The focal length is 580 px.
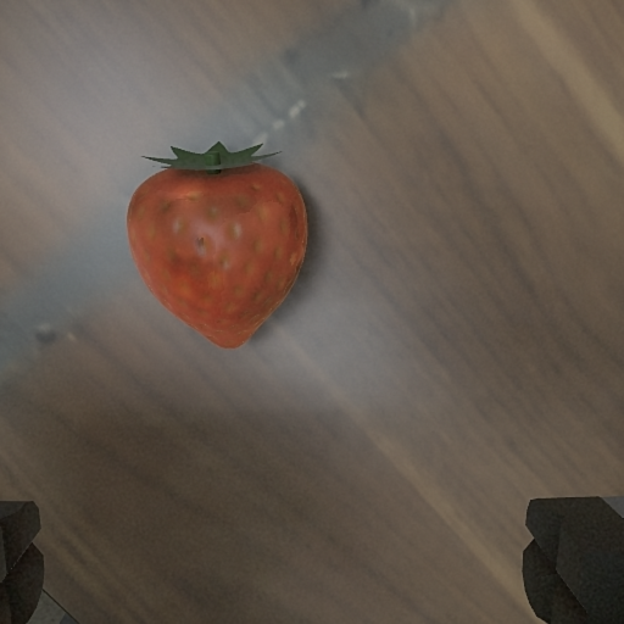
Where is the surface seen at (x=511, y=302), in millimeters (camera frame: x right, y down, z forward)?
(58, -3, 171)

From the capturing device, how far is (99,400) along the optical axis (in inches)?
6.79

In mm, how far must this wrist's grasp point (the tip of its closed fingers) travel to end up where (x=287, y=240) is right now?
64

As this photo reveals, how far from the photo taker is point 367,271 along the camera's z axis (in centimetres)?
16.9

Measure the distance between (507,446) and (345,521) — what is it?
0.06m

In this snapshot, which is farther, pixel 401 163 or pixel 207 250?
pixel 401 163

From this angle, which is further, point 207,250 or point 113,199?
point 113,199

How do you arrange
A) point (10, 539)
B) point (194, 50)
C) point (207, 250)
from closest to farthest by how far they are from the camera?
point (10, 539)
point (207, 250)
point (194, 50)

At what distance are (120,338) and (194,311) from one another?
0.05 metres

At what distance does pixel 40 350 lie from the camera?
0.17 m

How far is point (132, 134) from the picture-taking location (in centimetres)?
16.1

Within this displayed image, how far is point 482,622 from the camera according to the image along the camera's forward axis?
18.8 cm

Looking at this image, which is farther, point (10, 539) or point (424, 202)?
point (424, 202)

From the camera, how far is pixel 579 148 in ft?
0.54

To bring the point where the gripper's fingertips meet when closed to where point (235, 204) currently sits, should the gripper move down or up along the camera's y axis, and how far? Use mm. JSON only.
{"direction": "up", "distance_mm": 58}

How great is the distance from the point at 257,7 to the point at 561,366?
0.13 meters

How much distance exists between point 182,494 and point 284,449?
3.4 cm

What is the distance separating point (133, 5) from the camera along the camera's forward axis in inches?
6.12

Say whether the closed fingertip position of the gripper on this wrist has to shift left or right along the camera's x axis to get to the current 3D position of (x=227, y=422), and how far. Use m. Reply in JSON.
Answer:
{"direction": "left", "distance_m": 0.021}

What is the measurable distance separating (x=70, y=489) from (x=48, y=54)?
0.12 metres

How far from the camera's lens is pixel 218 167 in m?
0.13

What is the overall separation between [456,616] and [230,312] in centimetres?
12.8

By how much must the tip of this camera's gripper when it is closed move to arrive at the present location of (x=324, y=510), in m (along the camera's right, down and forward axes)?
(0.008, 0.026, 0.088)

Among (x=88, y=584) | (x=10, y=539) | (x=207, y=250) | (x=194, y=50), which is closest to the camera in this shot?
(x=10, y=539)

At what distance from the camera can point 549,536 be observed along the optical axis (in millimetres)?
84

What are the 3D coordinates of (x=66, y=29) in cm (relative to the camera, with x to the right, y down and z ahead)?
(-6.6, -7.5, 15.6)

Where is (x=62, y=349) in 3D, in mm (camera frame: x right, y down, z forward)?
(-72, 11, 170)
